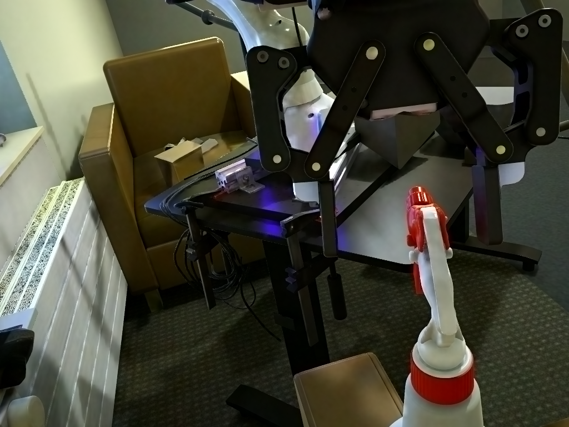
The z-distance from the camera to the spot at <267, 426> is 1.37 meters.
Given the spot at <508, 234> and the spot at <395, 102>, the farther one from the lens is the spot at <508, 234>.
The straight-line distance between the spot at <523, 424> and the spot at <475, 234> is 0.93 meters.
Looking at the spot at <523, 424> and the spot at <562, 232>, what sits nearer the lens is the spot at <523, 424>.
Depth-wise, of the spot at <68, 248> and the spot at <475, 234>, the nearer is the spot at <68, 248>.
